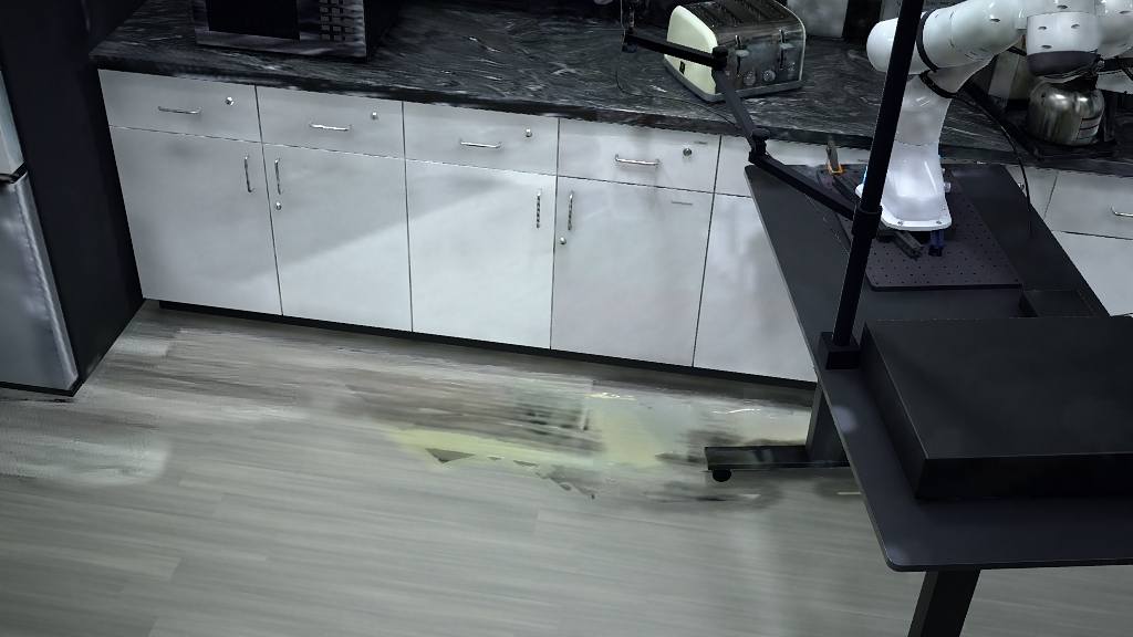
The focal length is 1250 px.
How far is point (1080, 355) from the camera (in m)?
2.12
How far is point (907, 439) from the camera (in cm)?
198.1
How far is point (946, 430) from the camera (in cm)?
195.6
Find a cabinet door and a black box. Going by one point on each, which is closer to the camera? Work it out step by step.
Cabinet door: at (654, 258), depth: about 328.5 cm
Black box: at (1062, 423), depth: about 198.0 cm
Comparison: 198.0 < 328.5
Answer: black box
